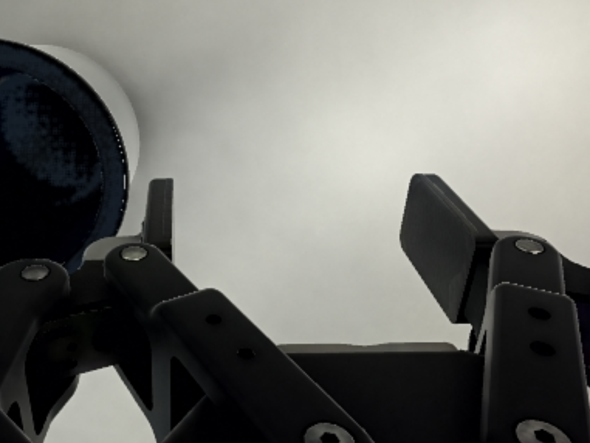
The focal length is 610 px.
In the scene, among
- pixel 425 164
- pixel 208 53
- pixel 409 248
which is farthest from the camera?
pixel 425 164

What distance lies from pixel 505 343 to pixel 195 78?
24.0 cm

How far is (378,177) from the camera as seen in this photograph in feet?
1.097

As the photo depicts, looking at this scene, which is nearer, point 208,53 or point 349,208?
point 208,53

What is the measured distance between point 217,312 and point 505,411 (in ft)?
0.134

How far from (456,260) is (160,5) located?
210 millimetres

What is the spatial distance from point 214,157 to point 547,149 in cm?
17.1

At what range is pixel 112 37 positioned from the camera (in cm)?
29.1

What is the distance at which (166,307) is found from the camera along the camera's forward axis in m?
0.095

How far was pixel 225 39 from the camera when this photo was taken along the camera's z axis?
0.987ft

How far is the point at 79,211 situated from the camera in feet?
0.976

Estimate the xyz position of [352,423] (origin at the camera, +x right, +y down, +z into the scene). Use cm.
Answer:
(0.7, 2.5, 7.8)

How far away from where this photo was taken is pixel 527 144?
0.342m

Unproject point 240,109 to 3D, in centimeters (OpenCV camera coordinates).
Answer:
(-2.8, -5.7, 31.2)

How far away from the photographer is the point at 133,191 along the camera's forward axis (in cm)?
31.5

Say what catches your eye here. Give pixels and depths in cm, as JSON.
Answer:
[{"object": "dark mug", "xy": [17, 121], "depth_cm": 28.2}]

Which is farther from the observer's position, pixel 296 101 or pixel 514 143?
pixel 514 143

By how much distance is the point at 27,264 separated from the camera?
10.9 cm
